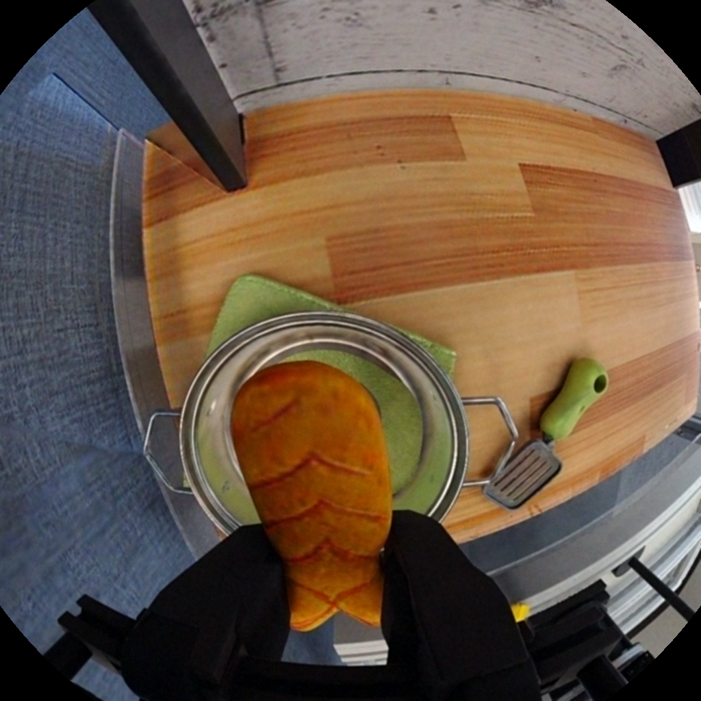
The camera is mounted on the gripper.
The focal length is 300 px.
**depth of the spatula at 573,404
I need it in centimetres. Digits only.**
11.5

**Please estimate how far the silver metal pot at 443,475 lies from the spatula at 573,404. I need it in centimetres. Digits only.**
7.8

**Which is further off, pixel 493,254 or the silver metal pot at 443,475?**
pixel 493,254

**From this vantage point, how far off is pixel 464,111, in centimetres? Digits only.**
11.4

